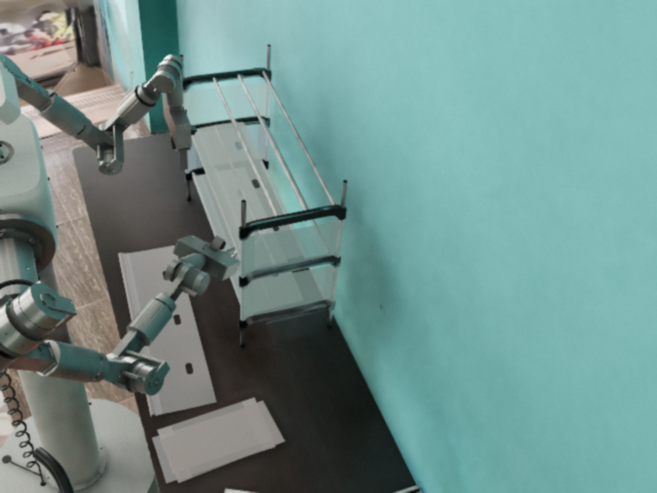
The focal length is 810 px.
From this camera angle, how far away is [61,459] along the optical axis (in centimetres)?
240.3

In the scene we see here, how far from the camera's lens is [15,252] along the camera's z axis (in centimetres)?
158.3

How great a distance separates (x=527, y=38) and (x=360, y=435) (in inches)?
49.56

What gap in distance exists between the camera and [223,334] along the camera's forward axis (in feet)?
7.745

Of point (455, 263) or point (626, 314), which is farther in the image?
point (455, 263)

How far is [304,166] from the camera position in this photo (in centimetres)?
242.8

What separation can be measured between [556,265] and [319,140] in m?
1.090

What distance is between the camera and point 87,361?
1.688m

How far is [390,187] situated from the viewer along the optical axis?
1.840m

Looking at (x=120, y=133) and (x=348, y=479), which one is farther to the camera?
(x=120, y=133)

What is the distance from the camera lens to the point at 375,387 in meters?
2.227

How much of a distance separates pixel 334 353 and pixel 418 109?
94.1 cm

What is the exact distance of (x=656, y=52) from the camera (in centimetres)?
98.3

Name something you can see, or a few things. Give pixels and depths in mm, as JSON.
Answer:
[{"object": "flat panel", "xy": [211, 415], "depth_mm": 2160}]

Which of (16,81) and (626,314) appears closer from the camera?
(626,314)

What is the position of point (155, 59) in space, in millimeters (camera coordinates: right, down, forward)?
(-844, -914, 3933)

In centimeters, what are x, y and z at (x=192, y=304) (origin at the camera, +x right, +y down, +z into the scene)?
(-41.0, 17.5, 243.2)

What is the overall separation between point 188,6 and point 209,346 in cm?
183.2
